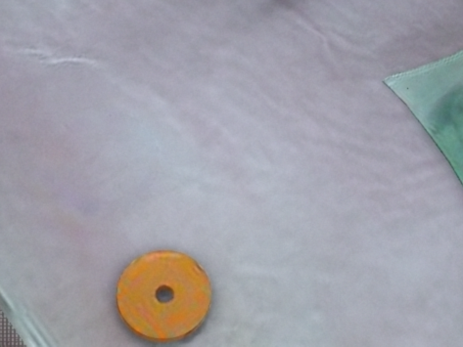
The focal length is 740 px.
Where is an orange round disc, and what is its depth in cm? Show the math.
Position in the image: (169, 265)
Endpoints: (116, 296), (211, 296)
Size in pixels = 211 - 116 = 95 px
True size ~ 8.8 cm
Depth = focal length * true size / size in pixels = 740 * 8.8 / 95 = 68.5 cm
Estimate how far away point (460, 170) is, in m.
0.837
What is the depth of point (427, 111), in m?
0.869
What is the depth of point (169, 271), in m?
0.709
